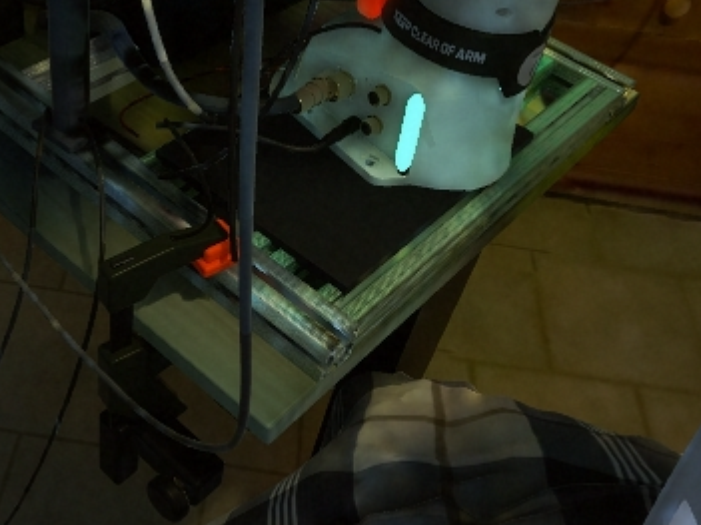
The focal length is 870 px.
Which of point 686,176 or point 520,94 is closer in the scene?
point 520,94

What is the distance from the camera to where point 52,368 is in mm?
1427

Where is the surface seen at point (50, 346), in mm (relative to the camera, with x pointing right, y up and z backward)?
(-523, -147, -1457)

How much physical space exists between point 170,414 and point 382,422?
7.50 inches

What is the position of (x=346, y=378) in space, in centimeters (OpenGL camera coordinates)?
(-0.7, -12.6, -95.1)

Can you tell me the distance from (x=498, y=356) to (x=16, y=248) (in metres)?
0.931

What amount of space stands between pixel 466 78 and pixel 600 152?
133.4cm

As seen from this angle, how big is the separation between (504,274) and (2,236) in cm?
100.1

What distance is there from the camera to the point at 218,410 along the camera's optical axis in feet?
4.737

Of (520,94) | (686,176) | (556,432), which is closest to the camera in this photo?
(520,94)

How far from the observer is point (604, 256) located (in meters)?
1.915

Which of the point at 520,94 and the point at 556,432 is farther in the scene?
the point at 556,432

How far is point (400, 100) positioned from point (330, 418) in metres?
0.426

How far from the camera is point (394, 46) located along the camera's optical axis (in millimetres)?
692

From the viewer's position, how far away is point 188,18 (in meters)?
0.813

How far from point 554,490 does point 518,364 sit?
1002 mm

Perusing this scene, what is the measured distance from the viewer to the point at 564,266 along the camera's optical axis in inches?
73.55

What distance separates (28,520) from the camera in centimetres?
123.7

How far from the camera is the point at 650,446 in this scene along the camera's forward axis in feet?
2.693

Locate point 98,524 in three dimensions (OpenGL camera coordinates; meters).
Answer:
(-0.378, -0.394, -1.259)

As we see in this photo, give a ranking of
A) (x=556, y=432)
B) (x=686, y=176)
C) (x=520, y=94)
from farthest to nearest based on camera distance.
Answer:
1. (x=686, y=176)
2. (x=556, y=432)
3. (x=520, y=94)

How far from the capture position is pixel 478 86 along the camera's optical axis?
26.82 inches

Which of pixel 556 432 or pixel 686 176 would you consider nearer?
pixel 556 432
